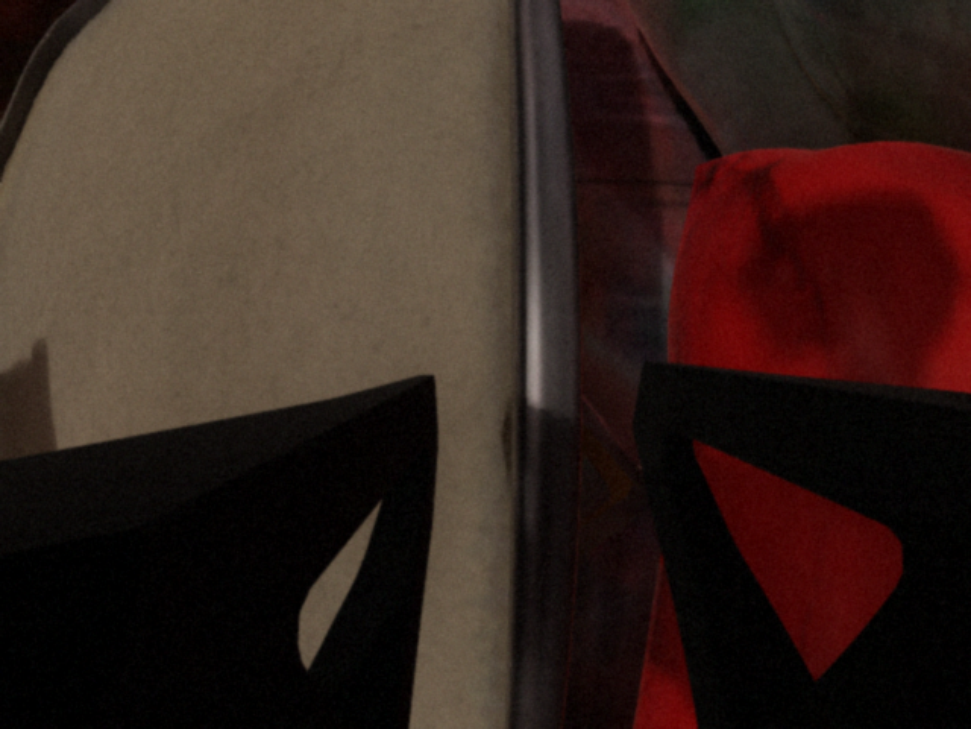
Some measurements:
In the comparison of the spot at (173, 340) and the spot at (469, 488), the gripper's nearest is the spot at (469, 488).
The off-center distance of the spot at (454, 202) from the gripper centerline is 18 millimetres to the left.
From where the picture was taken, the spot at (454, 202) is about 121 millimetres away.
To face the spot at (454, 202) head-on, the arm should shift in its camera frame up.
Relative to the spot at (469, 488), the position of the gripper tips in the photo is higher.
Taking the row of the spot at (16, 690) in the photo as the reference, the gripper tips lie above it.
